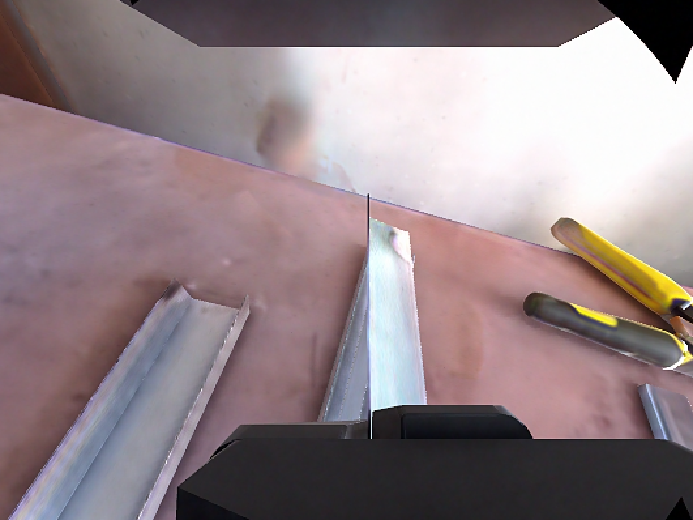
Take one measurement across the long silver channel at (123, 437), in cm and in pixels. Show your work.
Physical span ≈ 5.2 cm
Opposite edges: (83, 410), (174, 472)
Span in pixels = √((174 − 83)² + (472 − 410)²) = 110 px
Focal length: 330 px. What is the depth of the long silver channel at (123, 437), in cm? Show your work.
Distance from the camera = focal length × physical span ÷ span in pixels = 330 × 5.2 ÷ 110 = 15.6 cm
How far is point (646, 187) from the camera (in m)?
0.89
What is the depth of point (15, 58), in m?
0.77
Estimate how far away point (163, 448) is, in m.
0.17
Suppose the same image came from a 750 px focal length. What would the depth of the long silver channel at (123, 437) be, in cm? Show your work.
Distance from the camera = focal length × physical span ÷ span in pixels = 750 × 5.2 ÷ 110 = 35.5 cm
